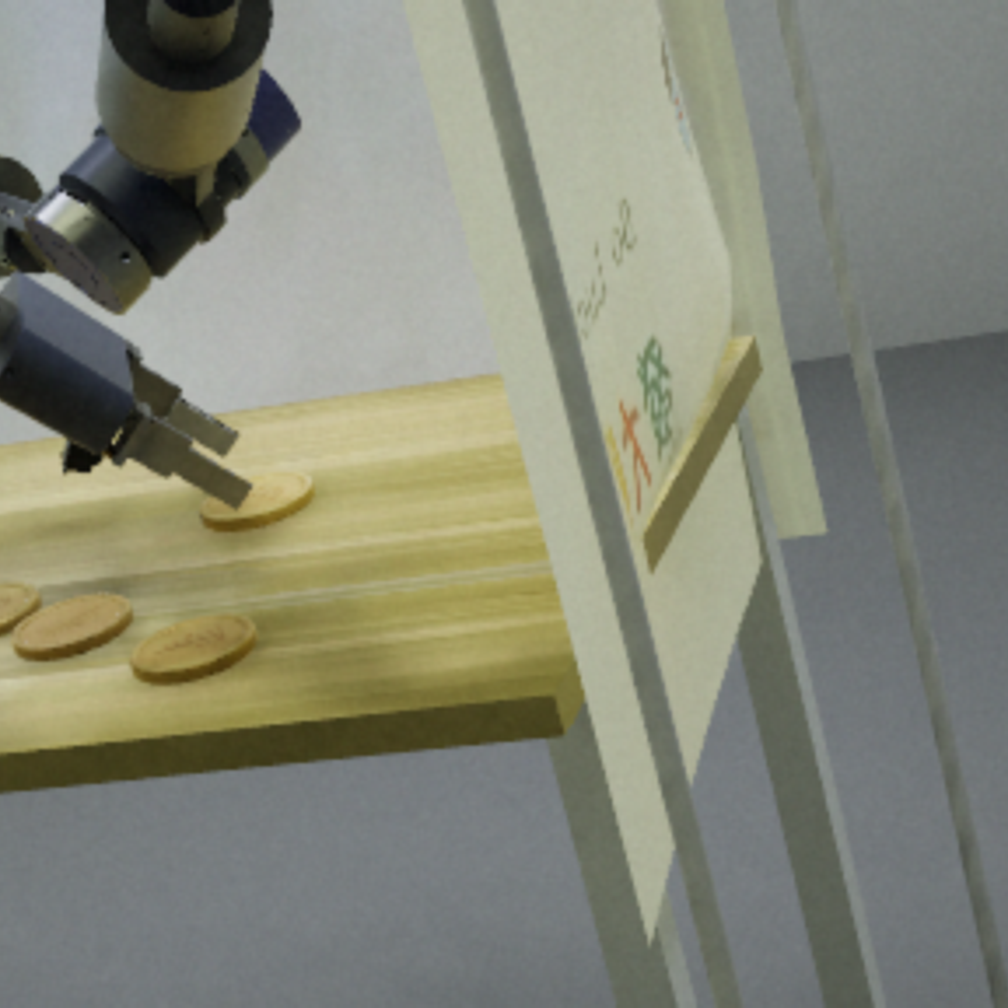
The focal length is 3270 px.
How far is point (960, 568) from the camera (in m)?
3.556
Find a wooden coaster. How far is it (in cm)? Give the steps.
Position in the image: (295, 495)
Opposite edges: (199, 520), (312, 483)
Size in the image = √((312 − 199)² + (520 − 483)²) = 119 px
Real size ≈ 7.7 cm
Depth = focal length × real size ÷ size in the image = 3270 × 7.7 ÷ 119 = 211.6 cm
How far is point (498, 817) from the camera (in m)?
3.296
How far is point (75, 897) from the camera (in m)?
3.384
